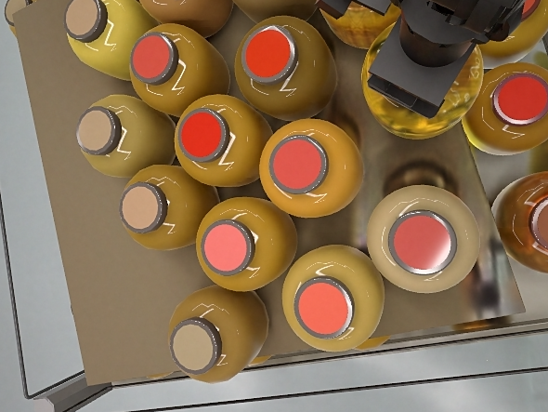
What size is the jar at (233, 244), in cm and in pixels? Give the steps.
Real size ≈ 13.6 cm
Endpoints: (195, 244), (297, 244)
Size in pixels = 297 - 195 = 102 px
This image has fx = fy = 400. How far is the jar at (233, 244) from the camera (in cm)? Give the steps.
Distance = focal length * real size / size in pixels = 400 * 13.6 / 102 = 53.3 cm
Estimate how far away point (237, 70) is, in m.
0.52
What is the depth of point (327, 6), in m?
0.34
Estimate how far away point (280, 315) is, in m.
0.60
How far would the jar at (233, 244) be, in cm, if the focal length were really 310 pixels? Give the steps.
Distance = focal length * real size / size in pixels = 310 * 13.6 / 102 = 41.3 cm
